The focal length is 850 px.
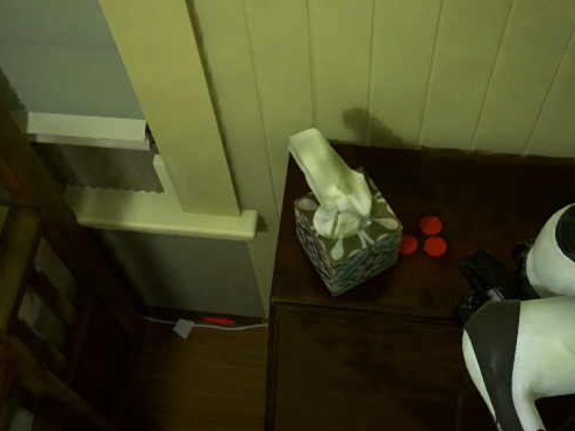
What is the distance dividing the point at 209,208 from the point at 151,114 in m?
0.35

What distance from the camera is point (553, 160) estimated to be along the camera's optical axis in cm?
133.8

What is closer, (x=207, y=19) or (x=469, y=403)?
(x=207, y=19)

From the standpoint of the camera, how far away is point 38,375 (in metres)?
1.39

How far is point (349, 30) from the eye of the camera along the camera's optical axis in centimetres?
113.3

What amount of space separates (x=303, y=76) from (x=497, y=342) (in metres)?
0.56

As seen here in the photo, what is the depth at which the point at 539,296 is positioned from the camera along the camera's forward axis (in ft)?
3.04

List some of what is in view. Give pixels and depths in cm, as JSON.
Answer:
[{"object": "patterned tissue box", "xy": [353, 251], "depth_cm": 115.2}, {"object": "white tissue", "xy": [320, 166], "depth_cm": 114.0}]

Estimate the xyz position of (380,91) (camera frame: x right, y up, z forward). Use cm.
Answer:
(13.6, 18.2, 125.7)

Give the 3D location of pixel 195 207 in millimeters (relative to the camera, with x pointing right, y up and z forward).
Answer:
(-181, 16, 1675)

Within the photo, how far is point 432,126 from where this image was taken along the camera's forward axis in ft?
4.36

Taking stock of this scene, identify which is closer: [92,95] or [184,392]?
[92,95]

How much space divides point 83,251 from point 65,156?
0.24m

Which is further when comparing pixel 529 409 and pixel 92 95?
pixel 92 95

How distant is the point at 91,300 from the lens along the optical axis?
1.88 meters

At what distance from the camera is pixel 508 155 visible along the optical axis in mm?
1385

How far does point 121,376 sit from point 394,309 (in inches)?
46.46

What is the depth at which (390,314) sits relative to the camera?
1.25m
